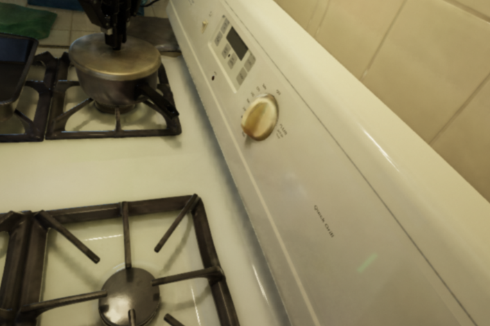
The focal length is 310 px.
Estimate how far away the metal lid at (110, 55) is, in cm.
53.6
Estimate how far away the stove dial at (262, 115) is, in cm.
36.5
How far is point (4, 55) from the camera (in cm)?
57.9
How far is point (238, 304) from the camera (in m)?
0.381
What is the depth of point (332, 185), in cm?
25.6
